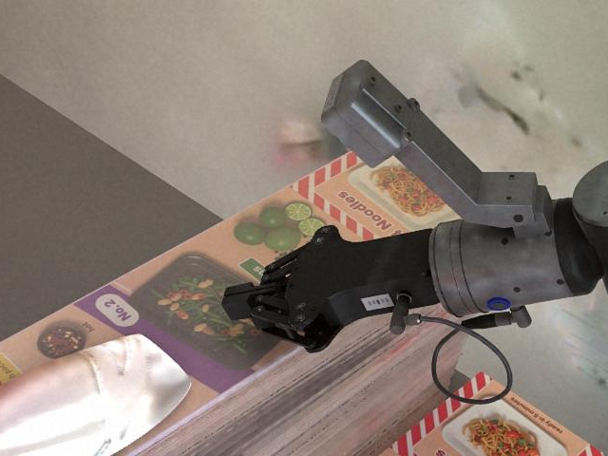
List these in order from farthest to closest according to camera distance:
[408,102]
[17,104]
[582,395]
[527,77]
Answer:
[582,395] → [527,77] → [17,104] → [408,102]

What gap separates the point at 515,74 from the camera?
1.71m

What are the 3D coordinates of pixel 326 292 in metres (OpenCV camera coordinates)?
(0.013, 0.038, 0.797)

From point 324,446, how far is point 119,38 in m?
1.41

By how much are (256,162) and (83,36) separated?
1.421 ft

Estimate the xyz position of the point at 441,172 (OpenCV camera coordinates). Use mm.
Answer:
(75, -30, 725)

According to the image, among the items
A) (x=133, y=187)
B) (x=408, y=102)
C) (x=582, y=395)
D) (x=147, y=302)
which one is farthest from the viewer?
(x=582, y=395)

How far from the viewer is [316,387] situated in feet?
3.02

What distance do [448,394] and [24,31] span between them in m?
1.84

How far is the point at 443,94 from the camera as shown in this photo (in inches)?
71.47

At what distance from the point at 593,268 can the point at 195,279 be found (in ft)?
0.95

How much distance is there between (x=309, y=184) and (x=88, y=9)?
1418mm

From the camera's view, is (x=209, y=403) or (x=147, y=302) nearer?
(x=209, y=403)

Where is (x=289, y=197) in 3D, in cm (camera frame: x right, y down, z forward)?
(-1.1, -2.3, 98.0)

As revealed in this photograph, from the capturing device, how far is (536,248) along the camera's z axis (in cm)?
74.2

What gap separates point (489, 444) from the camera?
1.06 meters

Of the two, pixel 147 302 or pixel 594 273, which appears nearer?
pixel 594 273

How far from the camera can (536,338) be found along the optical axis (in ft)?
6.28

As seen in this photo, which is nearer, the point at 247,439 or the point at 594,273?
the point at 594,273

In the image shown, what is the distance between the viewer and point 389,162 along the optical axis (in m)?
1.02

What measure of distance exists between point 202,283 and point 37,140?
580 mm

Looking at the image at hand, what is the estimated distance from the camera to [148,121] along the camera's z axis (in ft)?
7.69

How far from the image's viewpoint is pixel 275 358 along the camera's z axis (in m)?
0.85
